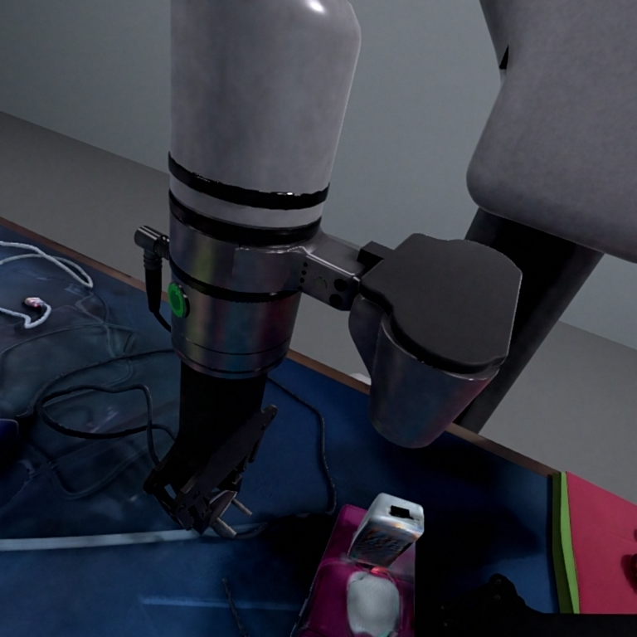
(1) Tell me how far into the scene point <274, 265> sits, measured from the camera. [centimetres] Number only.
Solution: 13
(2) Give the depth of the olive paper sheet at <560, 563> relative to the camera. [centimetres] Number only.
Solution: 35
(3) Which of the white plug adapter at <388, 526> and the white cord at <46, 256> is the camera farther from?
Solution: white cord
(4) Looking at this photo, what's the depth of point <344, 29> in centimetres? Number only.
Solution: 10
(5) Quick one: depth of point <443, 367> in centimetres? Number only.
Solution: 10
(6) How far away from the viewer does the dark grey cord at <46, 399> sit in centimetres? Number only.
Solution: 30
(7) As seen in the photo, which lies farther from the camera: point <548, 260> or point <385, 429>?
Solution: point <548, 260>
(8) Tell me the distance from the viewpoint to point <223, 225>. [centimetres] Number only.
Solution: 12
